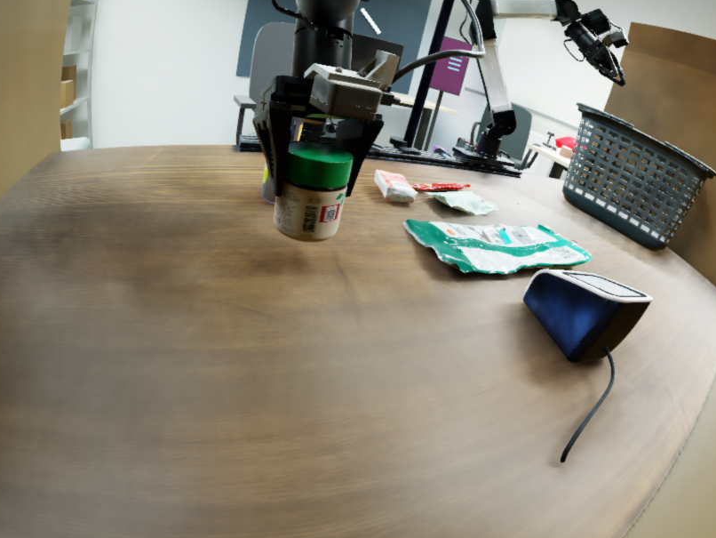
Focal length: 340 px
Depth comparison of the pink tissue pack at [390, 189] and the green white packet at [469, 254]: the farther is the pink tissue pack.
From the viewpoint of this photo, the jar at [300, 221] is 30.5 cm away.
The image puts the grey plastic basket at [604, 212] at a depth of 73.2 cm.
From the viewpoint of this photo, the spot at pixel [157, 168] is 48.5 cm away.
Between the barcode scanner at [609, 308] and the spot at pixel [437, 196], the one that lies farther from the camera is the spot at pixel [437, 196].
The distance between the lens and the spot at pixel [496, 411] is 23.6 cm.
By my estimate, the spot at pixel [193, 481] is 15.3 cm from the camera.
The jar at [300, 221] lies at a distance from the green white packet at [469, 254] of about 21.7 cm.
